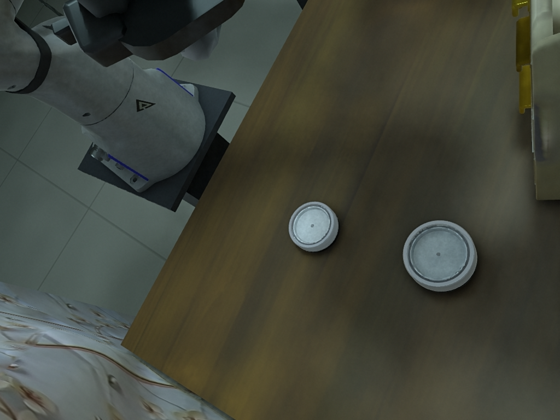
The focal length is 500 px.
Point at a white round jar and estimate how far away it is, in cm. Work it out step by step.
Pixel: (447, 269)
Edges: (423, 223), (456, 289)
Size in pixels = √((456 − 423)² + (289 − 223)²) = 74 px
Physical size ≈ 7.4 cm
Distance from the camera = focal length × physical size / size in pixels = 500 × 7.4 / 74 = 50.0 cm
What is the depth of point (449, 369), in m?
0.490
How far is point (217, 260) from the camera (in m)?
0.660
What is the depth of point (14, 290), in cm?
83.1
